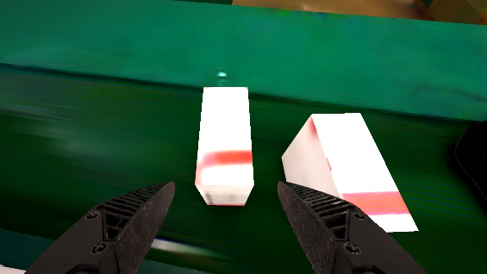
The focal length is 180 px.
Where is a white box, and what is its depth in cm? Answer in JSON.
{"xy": [219, 170], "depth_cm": 19.5}
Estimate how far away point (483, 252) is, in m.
0.268
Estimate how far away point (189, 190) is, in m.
0.315
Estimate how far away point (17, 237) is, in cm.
27.5
